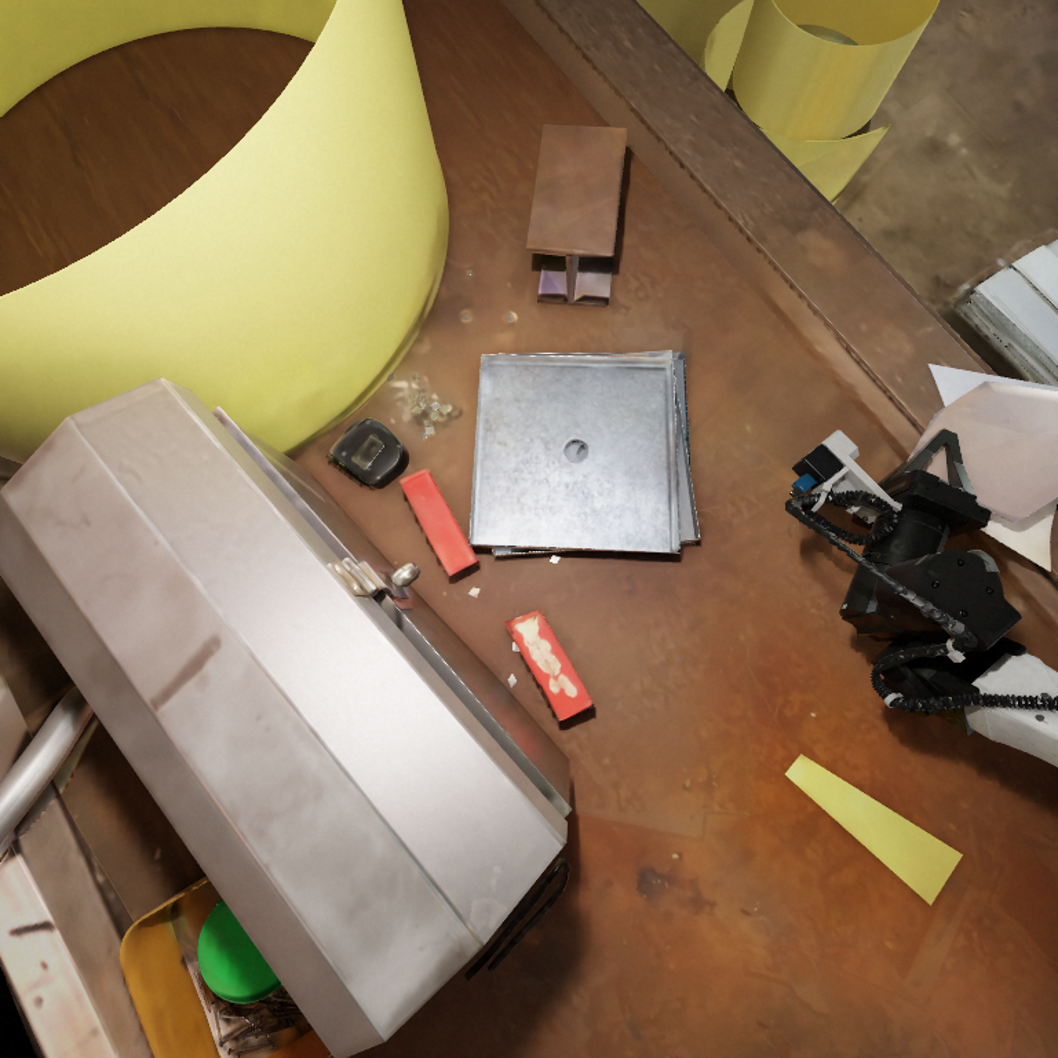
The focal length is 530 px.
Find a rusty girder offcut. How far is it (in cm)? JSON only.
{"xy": [588, 170], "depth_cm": 61.7}
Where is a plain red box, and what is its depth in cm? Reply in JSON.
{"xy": [430, 521], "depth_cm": 60.6}
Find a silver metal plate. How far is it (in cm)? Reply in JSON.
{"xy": [550, 489], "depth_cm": 61.6}
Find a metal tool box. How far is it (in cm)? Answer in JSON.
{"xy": [160, 551], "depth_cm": 36.7}
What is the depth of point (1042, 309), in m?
1.359
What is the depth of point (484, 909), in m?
0.309
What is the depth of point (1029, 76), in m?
1.600
